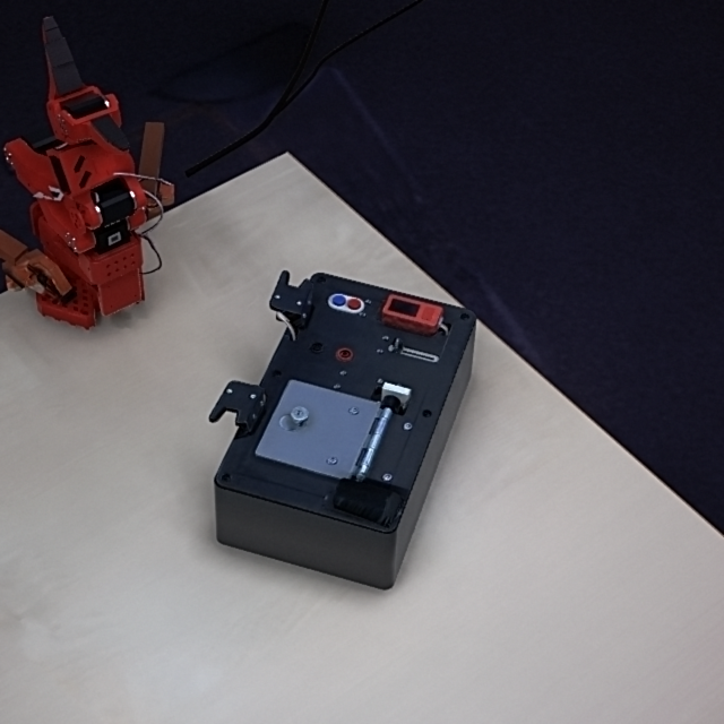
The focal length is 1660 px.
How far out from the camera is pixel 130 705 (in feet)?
4.216

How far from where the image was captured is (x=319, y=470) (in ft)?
4.392

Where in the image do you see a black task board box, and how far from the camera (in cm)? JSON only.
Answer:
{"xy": [333, 380], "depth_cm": 140.7}

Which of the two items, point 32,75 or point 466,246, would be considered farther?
point 32,75

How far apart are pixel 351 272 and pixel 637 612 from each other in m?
0.450

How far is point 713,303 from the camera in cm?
261.3

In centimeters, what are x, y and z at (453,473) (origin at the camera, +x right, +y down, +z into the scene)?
(7.9, 9.7, 144.6)

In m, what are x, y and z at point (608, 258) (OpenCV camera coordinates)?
(0.396, -0.166, 2.674)

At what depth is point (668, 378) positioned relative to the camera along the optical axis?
8.221 feet

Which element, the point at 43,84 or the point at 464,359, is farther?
the point at 43,84

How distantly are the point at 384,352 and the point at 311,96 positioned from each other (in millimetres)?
1564

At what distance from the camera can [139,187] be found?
143.1 centimetres

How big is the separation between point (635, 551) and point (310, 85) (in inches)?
67.21

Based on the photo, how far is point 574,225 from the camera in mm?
2723

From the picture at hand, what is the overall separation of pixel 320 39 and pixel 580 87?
1.578 feet

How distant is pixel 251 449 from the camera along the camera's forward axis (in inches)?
53.32

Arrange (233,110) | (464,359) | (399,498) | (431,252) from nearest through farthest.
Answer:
(399,498) → (464,359) → (431,252) → (233,110)

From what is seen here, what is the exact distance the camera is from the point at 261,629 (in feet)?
4.377
